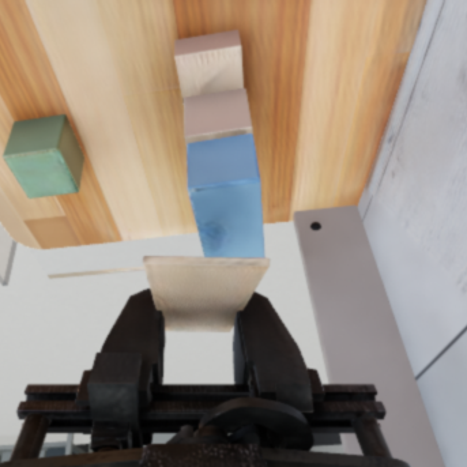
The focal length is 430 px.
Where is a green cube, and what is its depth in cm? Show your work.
Pixel: (34, 143)
Opposite edges: (37, 118), (49, 195)
Span in the image = √((49 - 37)² + (195 - 118)²) = 78 px
Physical span ≈ 4.0 cm
Distance from the camera = focal length × physical span / span in the image = 430 × 4.0 / 78 = 22.1 cm
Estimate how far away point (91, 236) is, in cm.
30.9
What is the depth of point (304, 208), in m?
0.29
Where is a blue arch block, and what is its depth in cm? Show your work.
Pixel: (236, 219)
Opposite edges: (190, 200), (261, 194)
Span in the image = √((261 - 190)² + (200 - 194)²) = 71 px
Physical span ≈ 2.9 cm
Distance from the camera = focal length × physical span / span in the image = 430 × 2.9 / 71 = 17.6 cm
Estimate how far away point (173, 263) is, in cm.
9.7
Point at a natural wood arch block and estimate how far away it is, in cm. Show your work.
Pixel: (232, 121)
Opposite edges: (184, 120), (249, 111)
Span in the image = √((249 - 184)² + (120 - 111)²) = 66 px
Physical span ≈ 2.9 cm
Distance from the camera = focal length × physical span / span in the image = 430 × 2.9 / 66 = 18.9 cm
